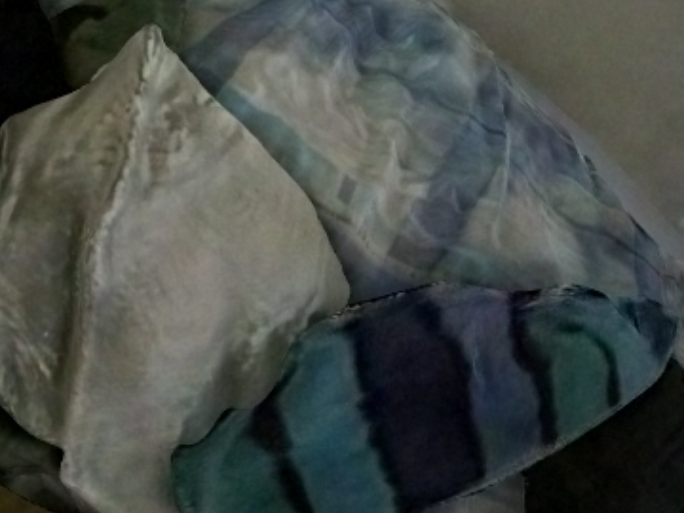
Please determine how far apart the white cloth at x=139, y=354 and the spot at x=261, y=506 are. Use millimetres. Return JSON. Answer: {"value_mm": 123}
Quick one: depth of the spot at x=293, y=312, in millimetres? Return JSON. Answer: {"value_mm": 253}
In terms of distance to the camera, which is greater: the spot at x=266, y=360 or the white cloth at x=139, y=354? Return JSON. Answer: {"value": "spot at x=266, y=360"}
In this picture, how far from the camera is the spot at x=177, y=415, in millimetres? Return JSON. Answer: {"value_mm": 200}
What's the distance to the spot at x=316, y=373 from the camera position, in millimetres? Return JSON. Answer: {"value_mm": 236}
Depth reading at the spot at x=63, y=399, in millimetres? Return JSON. Answer: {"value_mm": 175}
